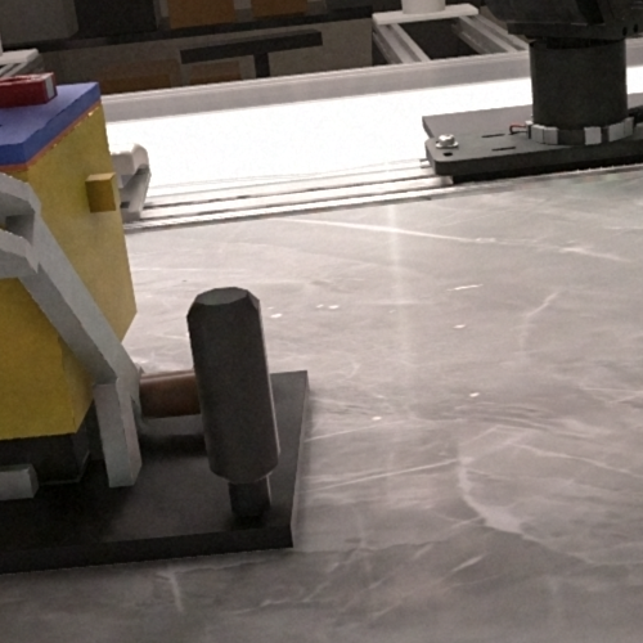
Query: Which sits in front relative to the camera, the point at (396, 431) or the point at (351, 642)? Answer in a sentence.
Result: That's the point at (351, 642).
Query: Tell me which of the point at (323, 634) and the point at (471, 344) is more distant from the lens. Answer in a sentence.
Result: My answer is the point at (471, 344).
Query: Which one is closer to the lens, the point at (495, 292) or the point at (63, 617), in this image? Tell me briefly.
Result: Should be the point at (63, 617).
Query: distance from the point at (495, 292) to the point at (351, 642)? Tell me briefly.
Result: 10.8 inches
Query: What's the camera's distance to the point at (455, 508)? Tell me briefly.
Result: 15.0 inches or so.
